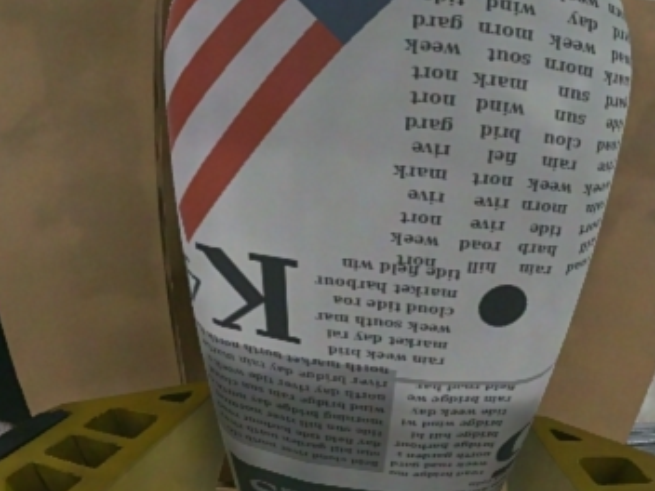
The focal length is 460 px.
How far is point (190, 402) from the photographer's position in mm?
80

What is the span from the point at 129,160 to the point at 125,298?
0.162 feet

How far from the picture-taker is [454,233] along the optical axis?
0.156 ft

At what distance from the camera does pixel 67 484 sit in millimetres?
52

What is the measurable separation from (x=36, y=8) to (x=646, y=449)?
61.7 centimetres

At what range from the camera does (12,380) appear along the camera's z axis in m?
0.25

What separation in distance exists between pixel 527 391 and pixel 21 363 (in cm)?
16.4

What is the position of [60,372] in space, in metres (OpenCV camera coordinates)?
(-0.102, 0.044, 0.147)

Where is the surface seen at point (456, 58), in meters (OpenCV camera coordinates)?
(0.012, -0.018, 0.040)

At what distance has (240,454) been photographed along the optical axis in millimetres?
75

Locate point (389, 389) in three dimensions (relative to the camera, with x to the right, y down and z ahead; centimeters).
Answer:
(0.8, 1.9, 5.9)

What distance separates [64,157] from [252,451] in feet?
0.38

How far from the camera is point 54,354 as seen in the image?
14.5 centimetres

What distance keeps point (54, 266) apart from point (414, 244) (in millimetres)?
137

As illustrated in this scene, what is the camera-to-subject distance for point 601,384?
149 mm

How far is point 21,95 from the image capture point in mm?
119

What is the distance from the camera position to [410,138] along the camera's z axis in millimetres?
44

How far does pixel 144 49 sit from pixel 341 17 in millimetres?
122
